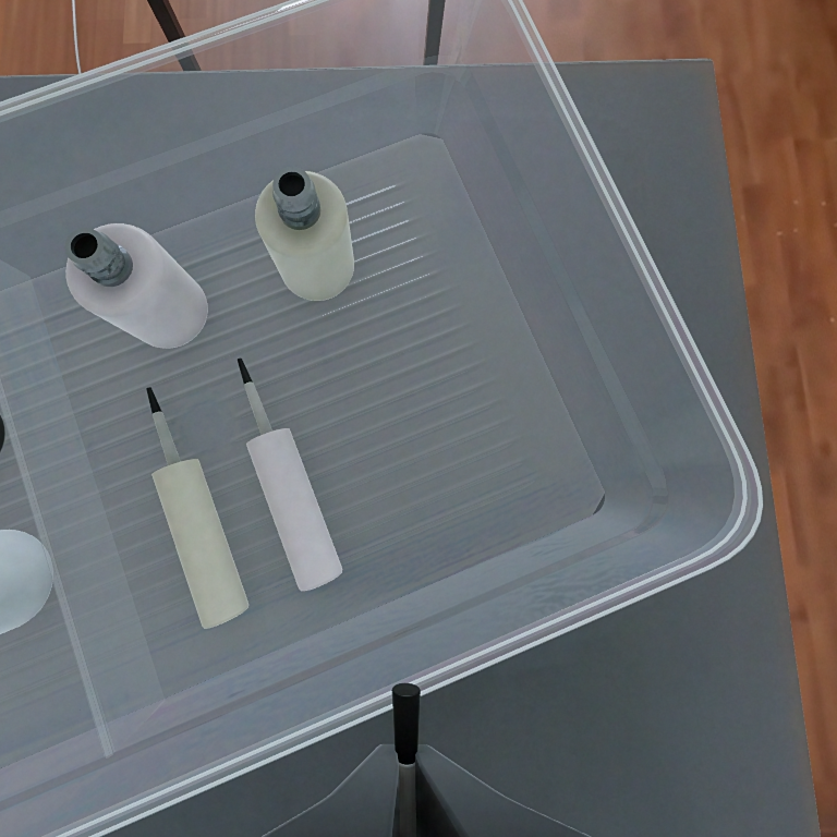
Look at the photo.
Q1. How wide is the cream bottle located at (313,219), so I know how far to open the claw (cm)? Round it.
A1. I'd put it at 3 centimeters.

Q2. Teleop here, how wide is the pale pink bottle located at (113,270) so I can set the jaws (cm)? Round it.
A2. About 3 centimeters across.

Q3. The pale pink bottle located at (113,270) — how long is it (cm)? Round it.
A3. Probably 5 centimeters.

